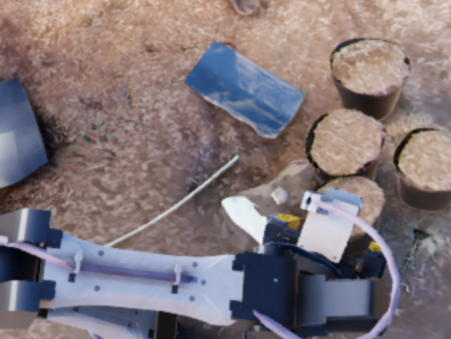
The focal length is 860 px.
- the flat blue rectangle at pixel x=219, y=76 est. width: 0.3 ft.
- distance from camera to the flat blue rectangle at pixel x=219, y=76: 4.2 ft.
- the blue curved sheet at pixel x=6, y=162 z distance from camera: 4.1 ft.
